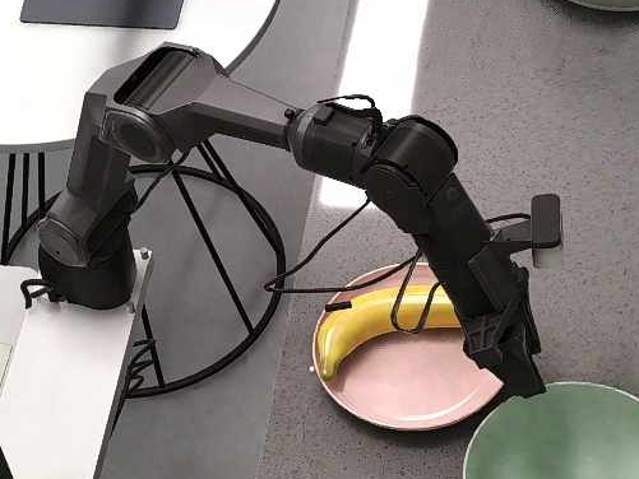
[request] distance camera pixel x=506, y=31
Give it in feet. Return JSON.
[reply] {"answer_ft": 6.3}
[request] how far away is pixel x=379, y=191 from the camera in this shot
Give it in feet. Return JSON.
[reply] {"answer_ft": 4.6}
[request] I'm trying to tell which is farther from the camera, pixel x=526, y=404 or pixel x=237, y=190. Return JSON.
[reply] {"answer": "pixel x=237, y=190"}
[request] How far is pixel x=513, y=463 from pixel x=506, y=31? Give it in feet. Return JSON.
[reply] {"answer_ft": 1.9}
[request] I want to know how far pixel x=237, y=190 is from pixel x=379, y=191. Give it in feet. Return JSON.
[reply] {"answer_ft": 4.1}
[request] How far is pixel x=109, y=107 from me, looking through this camera? Give it in feet. Return JSON.
[reply] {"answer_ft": 4.9}
[request] In this picture, how far from the camera is pixel x=513, y=463? Give it in feet. Return JSON.
[reply] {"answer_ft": 5.1}
[request] What's the distance to pixel x=575, y=370 from the camera position? Give it in feet. Return JSON.
[reply] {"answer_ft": 5.4}
